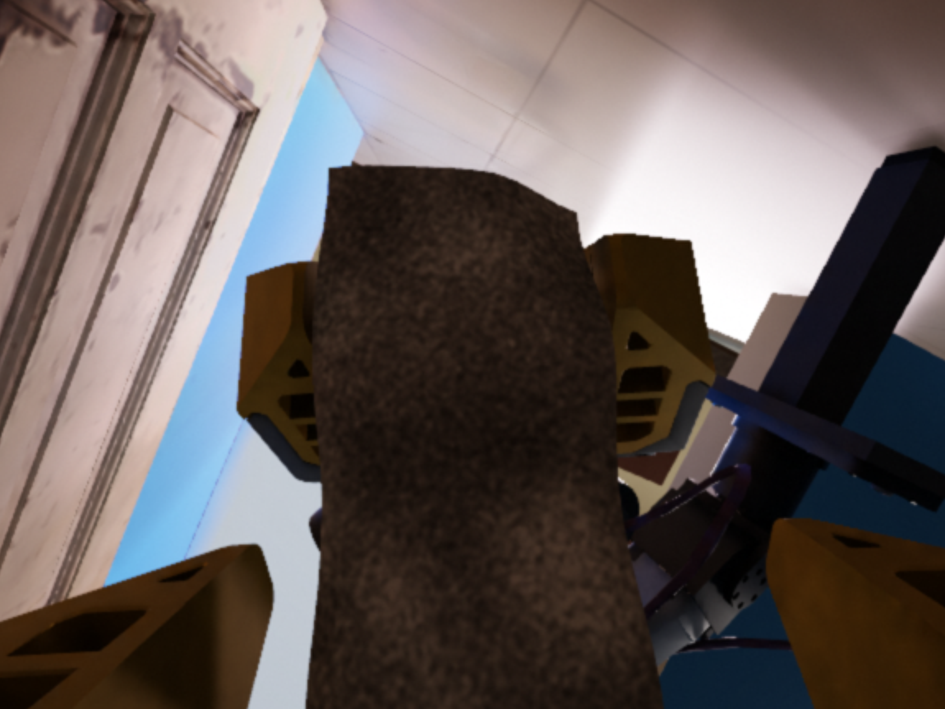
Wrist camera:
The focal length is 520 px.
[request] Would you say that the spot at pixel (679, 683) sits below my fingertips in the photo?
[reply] yes
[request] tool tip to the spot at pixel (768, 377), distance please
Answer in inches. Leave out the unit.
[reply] 14.6
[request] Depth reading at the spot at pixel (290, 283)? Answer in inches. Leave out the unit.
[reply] 3.9
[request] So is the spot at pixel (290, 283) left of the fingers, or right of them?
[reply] left
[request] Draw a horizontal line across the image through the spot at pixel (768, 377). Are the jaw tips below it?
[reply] yes
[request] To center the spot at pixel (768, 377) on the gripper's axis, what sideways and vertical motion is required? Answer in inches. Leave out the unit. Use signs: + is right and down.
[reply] 8.2, 4.6
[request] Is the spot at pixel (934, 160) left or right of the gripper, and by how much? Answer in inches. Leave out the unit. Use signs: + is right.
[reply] 11.6
